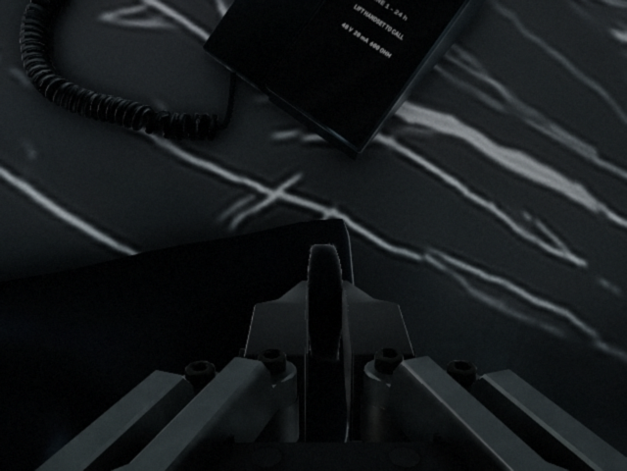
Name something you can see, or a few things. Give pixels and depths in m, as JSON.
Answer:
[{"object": "phone handset", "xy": [243, 30], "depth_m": 0.367}, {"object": "black phone cord", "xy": [36, 60], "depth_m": 0.367}, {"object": "black desk phone", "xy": [334, 76], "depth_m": 0.360}]

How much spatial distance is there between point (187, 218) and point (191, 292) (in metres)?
0.166

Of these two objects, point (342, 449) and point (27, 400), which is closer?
point (342, 449)

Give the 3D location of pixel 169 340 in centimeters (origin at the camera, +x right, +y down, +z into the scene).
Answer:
(-4.5, 3.3, 19.4)

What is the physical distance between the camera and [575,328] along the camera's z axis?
35.5 centimetres

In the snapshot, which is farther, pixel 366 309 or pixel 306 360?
pixel 366 309

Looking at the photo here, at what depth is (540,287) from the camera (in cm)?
36.2

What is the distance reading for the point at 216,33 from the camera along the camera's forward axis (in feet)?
1.214

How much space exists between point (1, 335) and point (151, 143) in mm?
188

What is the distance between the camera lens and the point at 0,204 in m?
0.347

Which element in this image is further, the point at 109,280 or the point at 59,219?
the point at 59,219

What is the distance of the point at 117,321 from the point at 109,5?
282mm

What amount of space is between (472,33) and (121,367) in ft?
1.122

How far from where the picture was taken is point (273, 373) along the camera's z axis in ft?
0.366

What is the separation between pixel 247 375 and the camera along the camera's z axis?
0.322 ft

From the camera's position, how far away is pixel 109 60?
38.9 cm

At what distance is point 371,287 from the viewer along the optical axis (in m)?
0.351

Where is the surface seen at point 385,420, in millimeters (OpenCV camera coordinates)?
(13, 34, 114)
